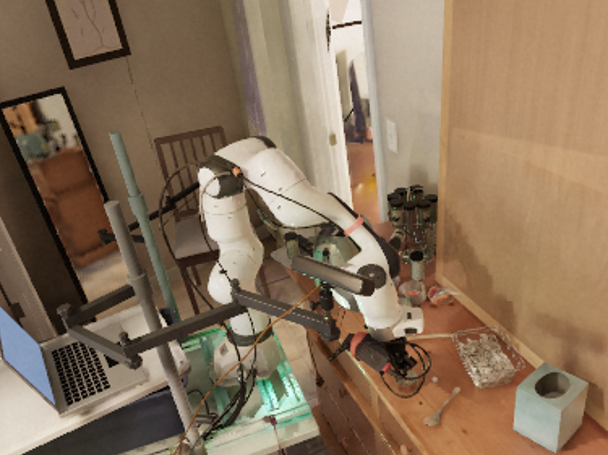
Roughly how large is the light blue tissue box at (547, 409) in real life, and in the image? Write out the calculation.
Real size ≈ 17.0 cm
Edges: (532, 440), (566, 372)
Size in the image = √((566 − 532)² + (440 − 372)²) = 76 px
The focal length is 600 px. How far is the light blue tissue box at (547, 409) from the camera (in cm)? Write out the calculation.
Distance = focal length × real size ÷ size in the image = 600 × 17.0 ÷ 76 = 134.2 cm
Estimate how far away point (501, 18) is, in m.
1.35
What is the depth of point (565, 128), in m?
1.25
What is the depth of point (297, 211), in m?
1.33
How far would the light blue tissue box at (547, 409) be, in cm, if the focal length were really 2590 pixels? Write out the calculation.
Distance = focal length × real size ÷ size in the image = 2590 × 17.0 ÷ 76 = 579.3 cm
